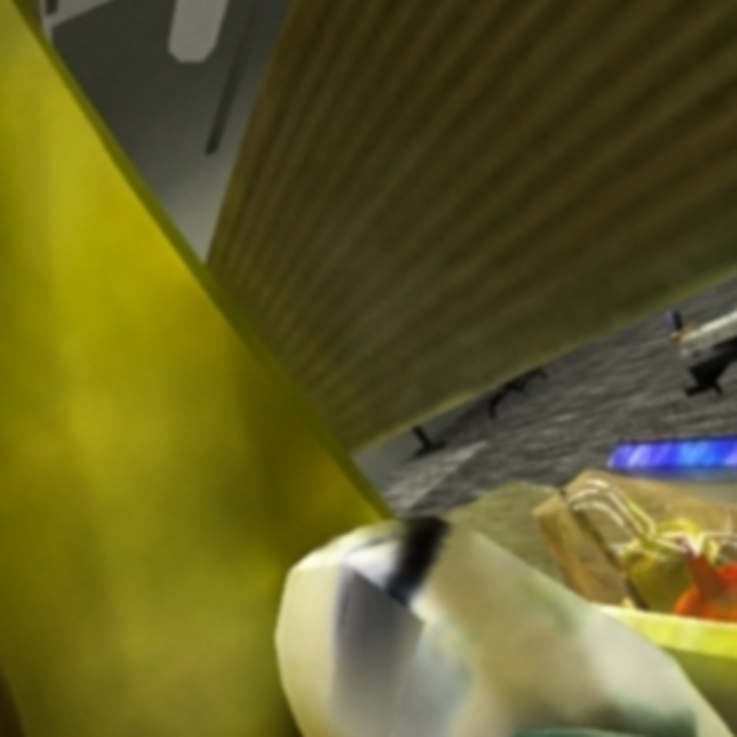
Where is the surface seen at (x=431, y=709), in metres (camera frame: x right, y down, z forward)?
(0.005, 0.031, 0.063)

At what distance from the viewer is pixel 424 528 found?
0.262 ft

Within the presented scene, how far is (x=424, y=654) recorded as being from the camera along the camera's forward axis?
0.065 m

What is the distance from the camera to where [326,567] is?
0.083 metres

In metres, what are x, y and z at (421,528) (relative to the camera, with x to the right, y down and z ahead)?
(0.006, 0.018, 0.080)

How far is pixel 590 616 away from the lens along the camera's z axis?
64mm

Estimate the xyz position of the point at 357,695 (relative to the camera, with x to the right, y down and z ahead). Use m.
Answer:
(-0.002, 0.033, 0.070)

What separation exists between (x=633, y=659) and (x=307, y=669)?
0.040 meters

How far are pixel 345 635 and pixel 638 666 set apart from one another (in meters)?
0.030

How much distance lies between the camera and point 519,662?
0.060 metres

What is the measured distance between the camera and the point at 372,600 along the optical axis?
0.071 m

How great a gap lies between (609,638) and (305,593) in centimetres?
4.2

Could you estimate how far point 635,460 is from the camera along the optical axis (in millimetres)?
354

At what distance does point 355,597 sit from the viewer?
7.3 cm

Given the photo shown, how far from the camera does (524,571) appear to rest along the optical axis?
0.235ft
